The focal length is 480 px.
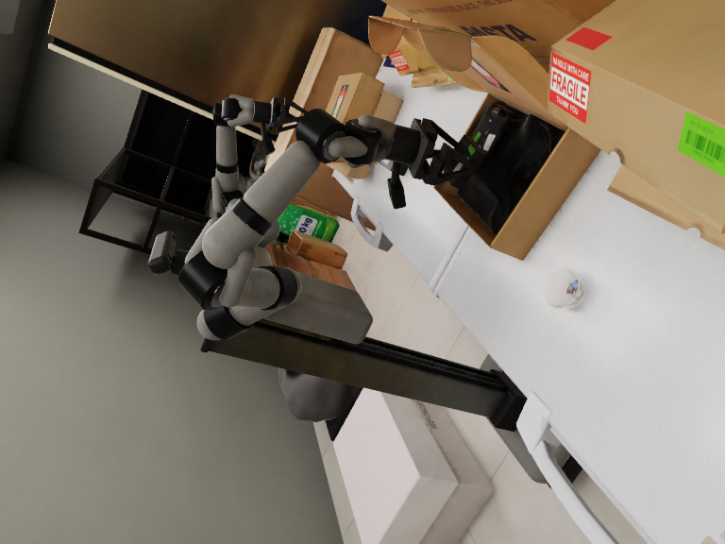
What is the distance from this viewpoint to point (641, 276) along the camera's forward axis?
1.950 feet

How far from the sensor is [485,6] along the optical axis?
0.65 meters

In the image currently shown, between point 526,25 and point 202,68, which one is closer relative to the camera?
point 526,25

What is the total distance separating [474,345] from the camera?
219.0 cm

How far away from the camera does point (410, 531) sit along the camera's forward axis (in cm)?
178.0

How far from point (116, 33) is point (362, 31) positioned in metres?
0.96

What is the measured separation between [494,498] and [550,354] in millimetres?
1379

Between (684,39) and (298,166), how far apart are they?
0.47 m

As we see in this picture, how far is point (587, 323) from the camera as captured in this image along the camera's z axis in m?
0.64

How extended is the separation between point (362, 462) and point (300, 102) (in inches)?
57.87

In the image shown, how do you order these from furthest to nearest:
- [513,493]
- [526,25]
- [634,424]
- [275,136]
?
[275,136]
[513,493]
[526,25]
[634,424]

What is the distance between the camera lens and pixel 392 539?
1773 millimetres

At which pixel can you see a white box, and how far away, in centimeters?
[382,446], 192.4 centimeters

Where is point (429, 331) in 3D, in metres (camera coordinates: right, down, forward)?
(0.349, 0.314, 2.539)

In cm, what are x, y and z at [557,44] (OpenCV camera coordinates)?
(19.9, -23.2, 49.5)

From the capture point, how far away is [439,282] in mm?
980

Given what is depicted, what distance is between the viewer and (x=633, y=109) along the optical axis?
39.7 centimetres
